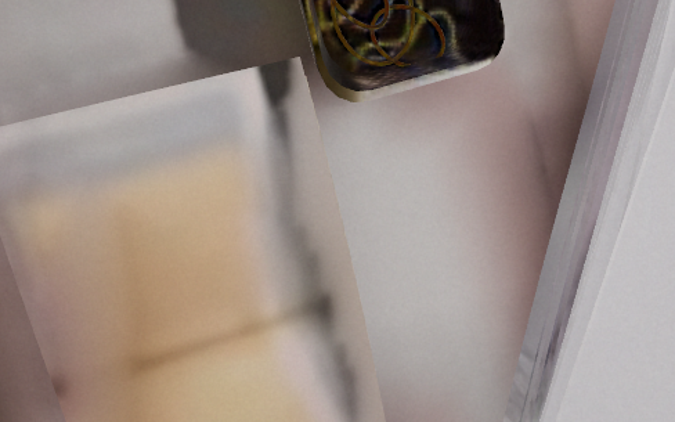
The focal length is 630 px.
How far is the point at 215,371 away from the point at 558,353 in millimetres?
116

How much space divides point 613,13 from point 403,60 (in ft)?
0.297

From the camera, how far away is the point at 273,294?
18.8 centimetres

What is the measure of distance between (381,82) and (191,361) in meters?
0.101

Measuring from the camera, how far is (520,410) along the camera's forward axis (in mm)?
229

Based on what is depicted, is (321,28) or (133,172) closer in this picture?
(133,172)

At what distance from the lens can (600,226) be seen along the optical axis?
21.1 centimetres

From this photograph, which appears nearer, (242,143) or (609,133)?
(242,143)

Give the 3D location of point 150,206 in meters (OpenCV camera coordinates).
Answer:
(-0.053, -0.001, 0.181)

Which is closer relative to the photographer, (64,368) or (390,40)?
(64,368)

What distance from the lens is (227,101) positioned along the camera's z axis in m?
0.181

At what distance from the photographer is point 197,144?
0.181m

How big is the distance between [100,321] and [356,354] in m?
0.075

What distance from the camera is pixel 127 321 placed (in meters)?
0.183

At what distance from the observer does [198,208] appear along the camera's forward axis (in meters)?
0.183

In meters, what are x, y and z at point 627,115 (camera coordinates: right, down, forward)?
(0.100, -0.033, 0.212)

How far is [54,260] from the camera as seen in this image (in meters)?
0.179
